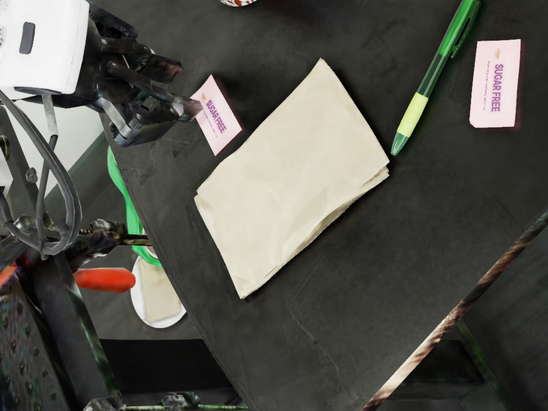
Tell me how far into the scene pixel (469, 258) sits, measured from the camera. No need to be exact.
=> Roughly 0.75 m.
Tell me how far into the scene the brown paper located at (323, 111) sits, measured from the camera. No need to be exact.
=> Roughly 0.84 m.
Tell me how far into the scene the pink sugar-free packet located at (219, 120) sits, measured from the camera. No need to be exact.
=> Roughly 0.91 m.
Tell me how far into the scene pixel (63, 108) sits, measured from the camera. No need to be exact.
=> Roughly 2.19 m.
